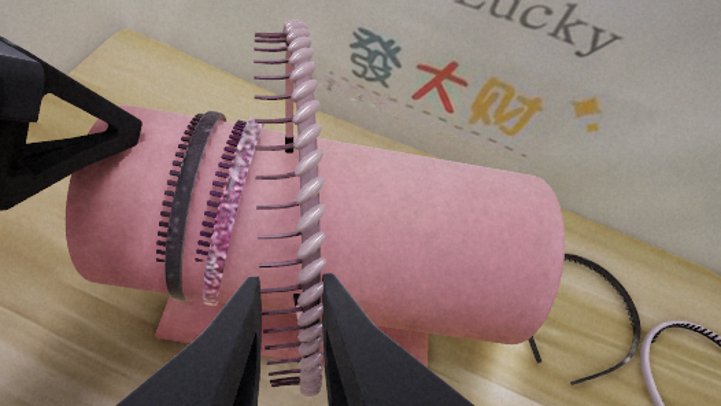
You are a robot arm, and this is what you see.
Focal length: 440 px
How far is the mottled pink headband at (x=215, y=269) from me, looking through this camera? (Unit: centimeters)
Around 23.6 centimeters.
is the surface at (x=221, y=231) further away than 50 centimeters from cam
no
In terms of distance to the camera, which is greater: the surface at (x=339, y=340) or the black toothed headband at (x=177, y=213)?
That would be the black toothed headband at (x=177, y=213).
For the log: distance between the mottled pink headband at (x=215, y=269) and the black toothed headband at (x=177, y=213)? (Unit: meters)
Roughly 0.036 meters in a straight line.
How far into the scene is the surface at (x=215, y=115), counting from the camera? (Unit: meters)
Its depth is about 0.261 meters.
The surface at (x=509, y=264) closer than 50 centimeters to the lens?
yes
